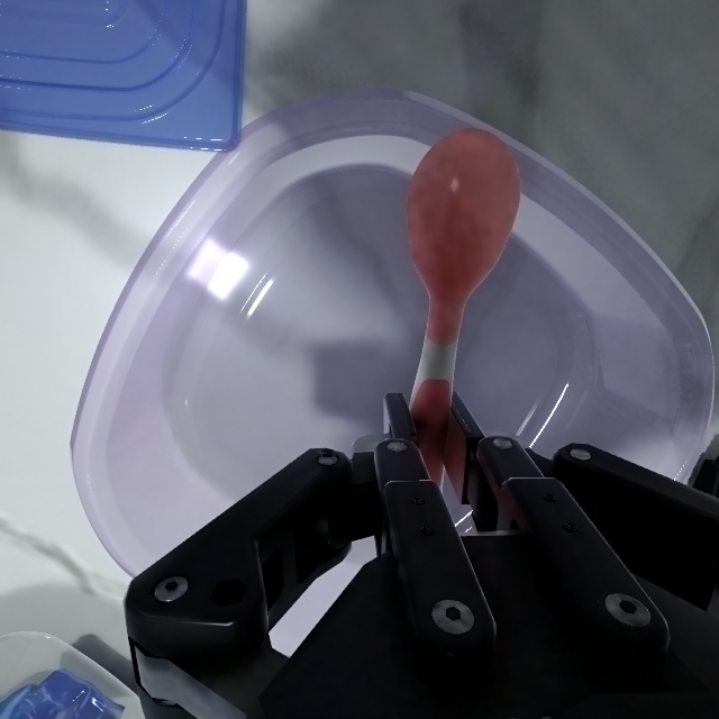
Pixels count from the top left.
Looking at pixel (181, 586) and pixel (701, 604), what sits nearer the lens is pixel (181, 586).
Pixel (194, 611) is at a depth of 7 cm.
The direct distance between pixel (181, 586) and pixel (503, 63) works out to 17 cm.
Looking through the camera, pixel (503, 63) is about 15 cm away.
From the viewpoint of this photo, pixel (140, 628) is 8 cm away.
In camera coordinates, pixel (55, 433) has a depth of 18 cm.
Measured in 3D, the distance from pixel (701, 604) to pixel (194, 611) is 10 cm.
